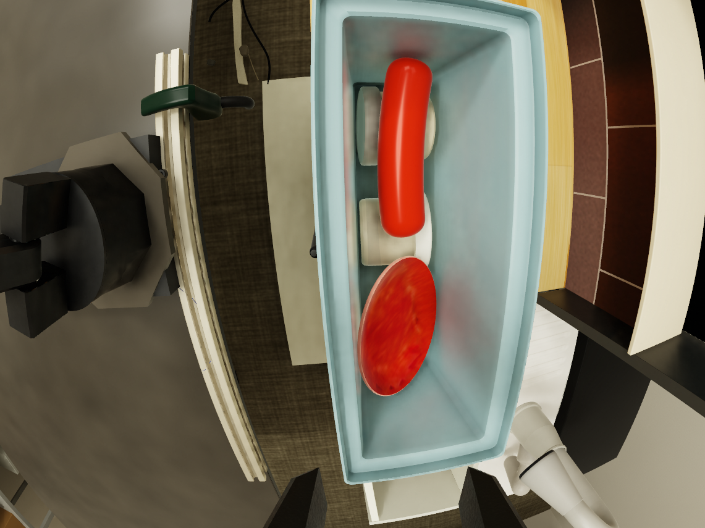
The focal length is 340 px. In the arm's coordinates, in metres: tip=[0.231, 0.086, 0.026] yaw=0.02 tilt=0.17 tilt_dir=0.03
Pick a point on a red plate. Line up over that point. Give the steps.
Red plate: pixel (407, 304)
Spot straight below the gripper: (362, 352)
Offset right in the image ≈ 0.037 m
Offset up in the image ≈ 0.009 m
Image right, in the arm's axes = (cos(yaw), sin(yaw)) = (cos(0.02), sin(0.02)) = (1.000, 0.020)
Image up, in the arm's axes = (-sin(yaw), cos(yaw)) = (-0.020, 1.000)
Move = offset right * image right + offset up * image up = 0.037 * (1.000, 0.020) + 0.009 * (-0.020, 1.000) = (0.037, 0.010) m
Goal = tip + move = (0.231, 0.086) + (0.037, 0.010) = (0.268, 0.096) m
Distance to move = sqrt(0.037^2 + 0.010^2) = 0.038 m
Already lined up (within 0.02 m)? 0.038 >= 0.02, so no
